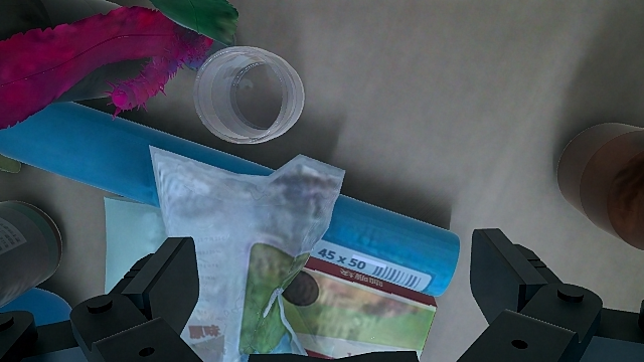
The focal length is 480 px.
1. The clear glass at column 253, row 114: how much farther than the colourful feather toy at column 165, row 35?
A. 0.9in
B. 0.3in
C. 0.5in
D. 1.8in
D
2. Compute the depth of the spot at column 53, row 107 in camera coordinates.
A. 6.0in
B. 11.3in
B
3. Quick one: depth of the spot at column 56, row 93?
A. 8.0in
B. 2.9in
C. 4.8in
D. 13.3in
A
4. the spot at column 325, row 265 vs the spot at column 49, row 24, which is further away
A. the spot at column 325, row 265
B. the spot at column 49, row 24
A
5. Of the two, the spot at column 117, row 312 and the spot at column 145, row 217, which one is farther back?
A. the spot at column 145, row 217
B. the spot at column 117, row 312
A
6. What's the distance between the colourful feather toy at column 165, row 35 and the clear glass at column 253, row 114?
A. 1.1in
B. 2.8in
C. 1.7in
B
